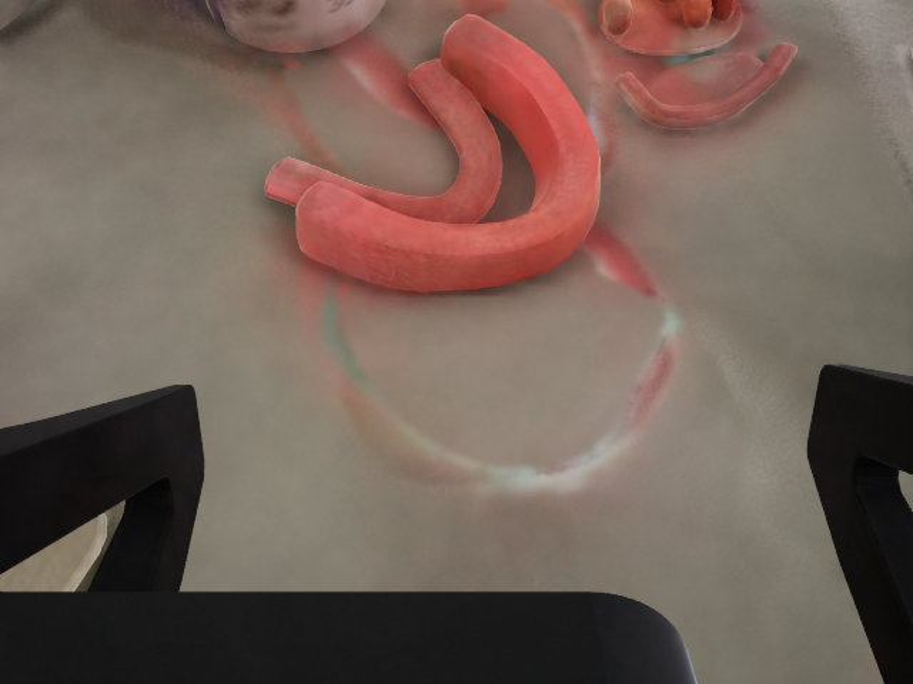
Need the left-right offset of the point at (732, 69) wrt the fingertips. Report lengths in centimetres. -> Roughly 6.1 cm to the right for the point at (732, 69).
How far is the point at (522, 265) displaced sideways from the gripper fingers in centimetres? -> Roughly 0.7 cm to the right.
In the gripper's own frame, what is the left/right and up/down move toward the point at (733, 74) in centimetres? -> The move is 6.1 cm to the right and 2.4 cm up.
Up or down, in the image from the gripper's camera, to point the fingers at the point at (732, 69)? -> Up, in its own frame.
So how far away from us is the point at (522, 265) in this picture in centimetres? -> 20.5 cm, roughly.
